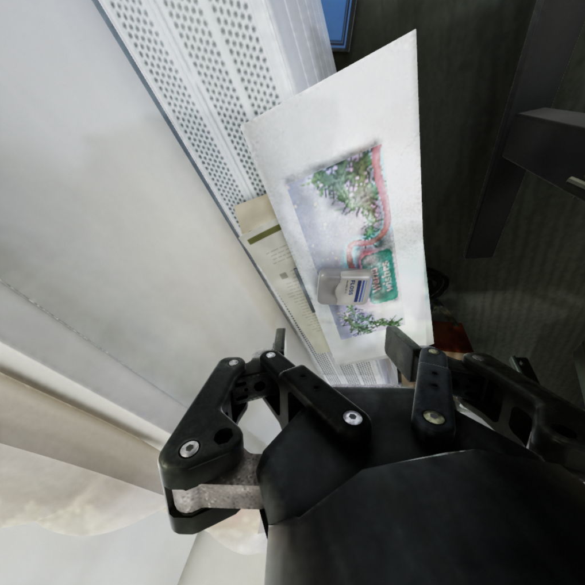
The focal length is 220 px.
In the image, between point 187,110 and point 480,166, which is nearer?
point 187,110

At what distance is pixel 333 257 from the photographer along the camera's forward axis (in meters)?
0.223

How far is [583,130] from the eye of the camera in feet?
1.034

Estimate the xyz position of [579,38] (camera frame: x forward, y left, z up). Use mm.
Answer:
(434, -564, 499)

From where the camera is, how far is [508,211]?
57.6 centimetres

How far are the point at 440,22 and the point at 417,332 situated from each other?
0.653 meters

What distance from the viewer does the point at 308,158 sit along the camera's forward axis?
17.3cm

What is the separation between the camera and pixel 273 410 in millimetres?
110

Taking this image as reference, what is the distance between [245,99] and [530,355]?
1451 millimetres

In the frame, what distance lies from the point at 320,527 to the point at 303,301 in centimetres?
23.4

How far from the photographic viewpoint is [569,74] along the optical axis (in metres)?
0.466

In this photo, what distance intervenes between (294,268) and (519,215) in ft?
2.672

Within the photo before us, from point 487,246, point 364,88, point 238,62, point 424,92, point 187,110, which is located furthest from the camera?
point 487,246

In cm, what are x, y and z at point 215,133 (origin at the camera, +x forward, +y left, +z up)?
(20.8, 7.1, 14.8)

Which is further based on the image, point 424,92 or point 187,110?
point 424,92

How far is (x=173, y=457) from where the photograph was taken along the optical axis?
0.064 metres

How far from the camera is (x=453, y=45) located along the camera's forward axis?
477 mm

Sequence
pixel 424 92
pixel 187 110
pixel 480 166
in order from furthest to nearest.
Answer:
pixel 480 166, pixel 424 92, pixel 187 110

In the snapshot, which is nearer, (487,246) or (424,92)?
(424,92)

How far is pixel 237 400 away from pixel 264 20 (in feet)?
0.799

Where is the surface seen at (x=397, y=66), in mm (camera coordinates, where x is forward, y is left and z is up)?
(141, -67, 143)

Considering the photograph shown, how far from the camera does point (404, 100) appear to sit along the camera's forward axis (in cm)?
15.0

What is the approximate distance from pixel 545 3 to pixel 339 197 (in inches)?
22.91
